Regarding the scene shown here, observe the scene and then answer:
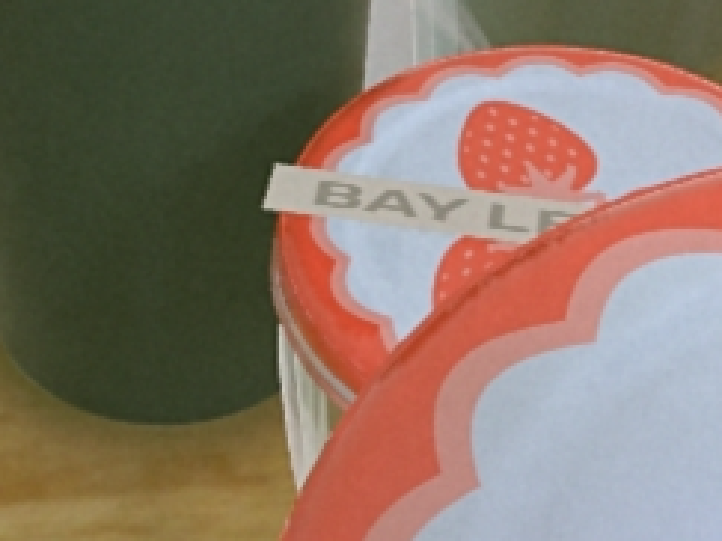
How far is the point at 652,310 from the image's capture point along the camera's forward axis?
0.10m

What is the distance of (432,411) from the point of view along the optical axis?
0.10 meters

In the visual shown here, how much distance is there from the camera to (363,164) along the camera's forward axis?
26.2 centimetres

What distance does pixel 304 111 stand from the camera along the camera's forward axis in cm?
29.9

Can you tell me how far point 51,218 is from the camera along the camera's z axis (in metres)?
0.31

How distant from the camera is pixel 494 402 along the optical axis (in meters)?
0.10

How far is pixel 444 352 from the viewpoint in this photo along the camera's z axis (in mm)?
99

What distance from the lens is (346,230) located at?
25.2 cm

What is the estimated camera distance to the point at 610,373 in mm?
99
